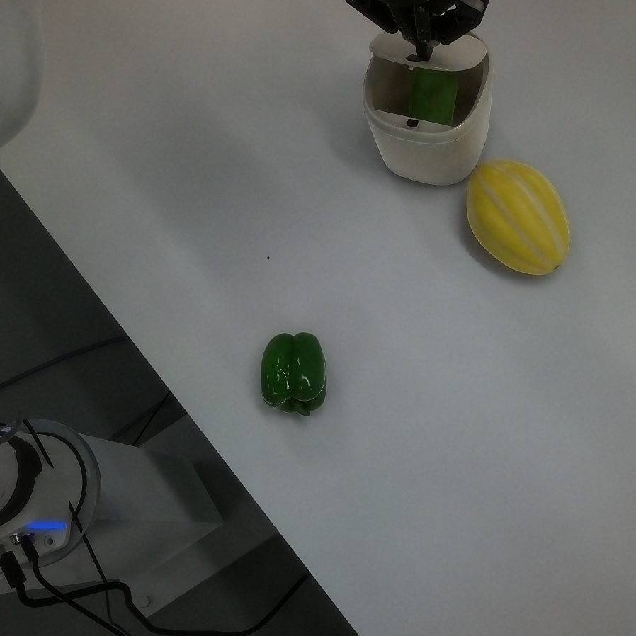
* **Distance (the yellow striped melon at 532,221, the dark green bell pepper at 294,360) (cm):** 29.3
* **the dark green bell pepper at 294,360 distance from viewpoint (cm):** 88.5
* **closer: the yellow striped melon at 532,221 or pixel 130,188:** yellow striped melon at 532,221
* **3D dist pixel 546,290 to pixel 447,515 (cm):** 27.6
* **pixel 164,115 depth beyond pixel 546,290 (cm):** 15.9
* **depth at pixel 552,69 (cm):** 98.5
* **pixel 351,231 camera distance (cm):** 98.4
